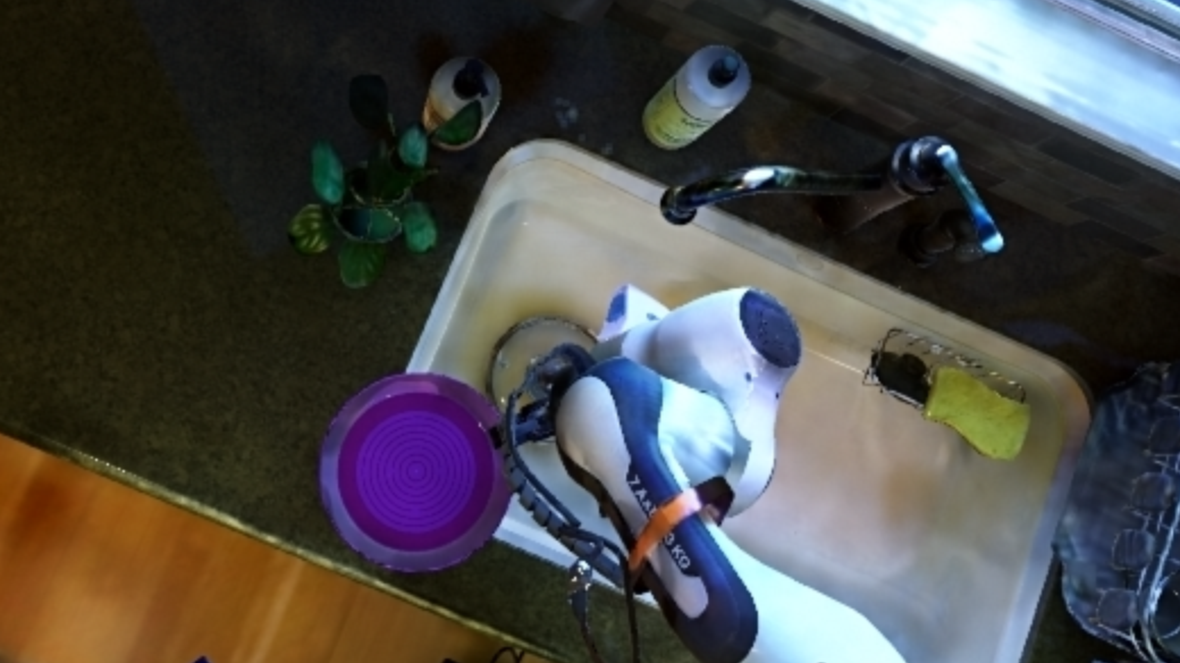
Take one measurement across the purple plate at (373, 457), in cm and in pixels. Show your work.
Real span ≈ 18.7 cm
Opposite edges: (398, 374), (428, 571)
Span in the image = √((428 − 398)² + (571 − 374)²) = 199 px
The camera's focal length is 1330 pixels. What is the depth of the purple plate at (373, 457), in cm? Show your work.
Depth = focal length × real span / span in the image = 1330 × 18.7 / 199 = 125.0 cm
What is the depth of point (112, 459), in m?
1.285
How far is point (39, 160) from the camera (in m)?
1.315
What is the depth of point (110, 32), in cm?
134.3
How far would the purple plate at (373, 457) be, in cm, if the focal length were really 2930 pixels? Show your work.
Depth = focal length × real span / span in the image = 2930 × 18.7 / 199 = 275.3 cm
